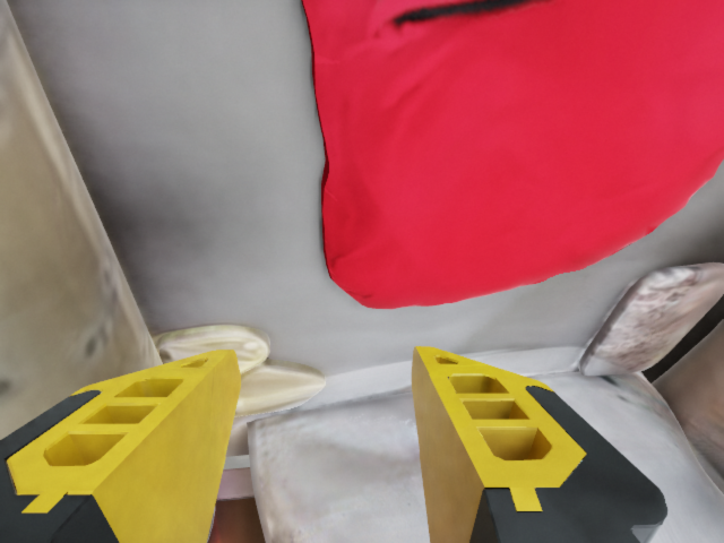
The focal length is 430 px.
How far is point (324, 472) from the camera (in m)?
0.371
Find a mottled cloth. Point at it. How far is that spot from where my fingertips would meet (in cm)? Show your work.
Where the fingertips would meet: at (326, 366), depth ~ 12.5 cm
Mottled cloth: at (663, 303), depth ~ 35.7 cm
Ahead = object depth - fingertip depth = 35.7 - 12.5 = 23.2 cm
Right of the fingertips ~ 26.1 cm
Down from the fingertips ~ -0.1 cm
Total distance = sqrt(ahead**2 + right**2 + down**2) = sqrt(23.2**2 + 26.1**2 + (-0.1)**2) = 34.9 cm
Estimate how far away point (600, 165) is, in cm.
22.7
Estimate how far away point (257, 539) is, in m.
0.461
